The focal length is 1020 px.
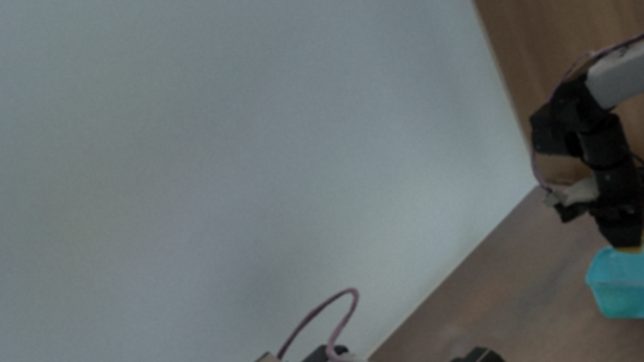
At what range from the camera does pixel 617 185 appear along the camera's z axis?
1379mm

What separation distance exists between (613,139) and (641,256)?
237 mm

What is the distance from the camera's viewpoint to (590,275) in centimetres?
149.3

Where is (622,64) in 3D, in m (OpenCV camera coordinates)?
(0.364, -0.142, 1.256)

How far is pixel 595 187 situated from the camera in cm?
143.0

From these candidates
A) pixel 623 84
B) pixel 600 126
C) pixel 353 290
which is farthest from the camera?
pixel 600 126

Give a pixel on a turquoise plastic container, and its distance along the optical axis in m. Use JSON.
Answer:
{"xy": [617, 276], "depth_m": 1.538}

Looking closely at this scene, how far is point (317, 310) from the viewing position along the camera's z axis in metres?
1.076

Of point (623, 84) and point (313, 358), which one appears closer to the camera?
point (313, 358)

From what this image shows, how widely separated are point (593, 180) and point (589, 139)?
0.109 m

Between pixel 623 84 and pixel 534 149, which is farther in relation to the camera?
pixel 534 149

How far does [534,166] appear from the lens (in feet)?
4.811

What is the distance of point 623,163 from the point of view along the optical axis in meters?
1.372

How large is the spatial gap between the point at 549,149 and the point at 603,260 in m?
0.216

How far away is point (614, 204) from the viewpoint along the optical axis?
1.387m

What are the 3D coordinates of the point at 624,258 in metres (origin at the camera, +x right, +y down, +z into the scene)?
(0.442, 0.112, 1.518)

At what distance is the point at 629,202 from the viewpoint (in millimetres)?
1371
